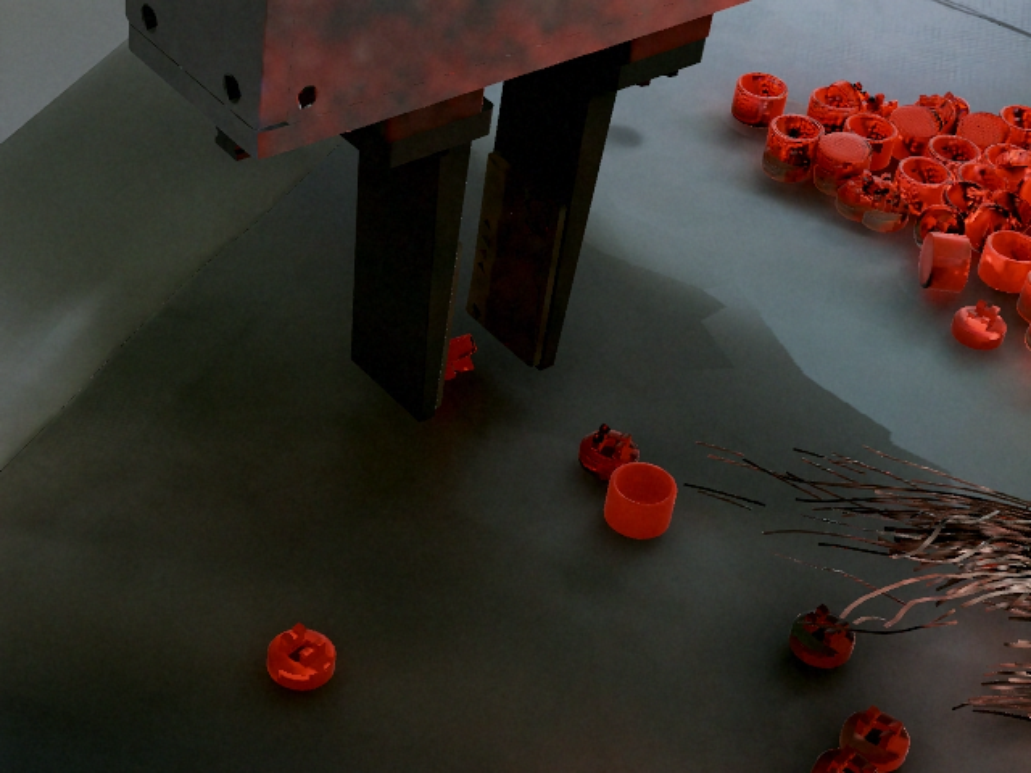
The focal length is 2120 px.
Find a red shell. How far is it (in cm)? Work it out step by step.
Position in the image: (865, 124)
Endpoints: (859, 114), (889, 159)
Span in pixels = √((889 - 859)² + (159 - 114)²) = 54 px
Physical span ≈ 1.5 cm
Depth = focal length · physical span / span in pixels = 2120 · 1.5 / 54 = 58.9 cm
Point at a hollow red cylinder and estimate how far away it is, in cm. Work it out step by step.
Position in the image: (638, 504)
Endpoints: (633, 537), (647, 464)
Span in pixels = √((647 - 633)² + (537 - 464)²) = 74 px
Physical span ≈ 1.7 cm
Depth = focal length · physical span / span in pixels = 2120 · 1.7 / 74 = 48.7 cm
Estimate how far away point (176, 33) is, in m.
0.377
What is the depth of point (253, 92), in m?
0.363
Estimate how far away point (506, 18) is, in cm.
39.2
